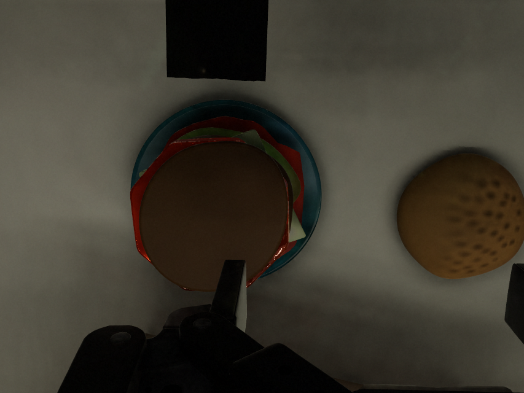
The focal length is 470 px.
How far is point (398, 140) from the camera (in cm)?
24.9
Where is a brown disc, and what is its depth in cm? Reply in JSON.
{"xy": [233, 191], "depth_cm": 19.1}
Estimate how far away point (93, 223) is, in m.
0.261
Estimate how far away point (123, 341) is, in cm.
10.5
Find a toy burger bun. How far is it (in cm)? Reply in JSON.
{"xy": [453, 206], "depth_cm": 23.7}
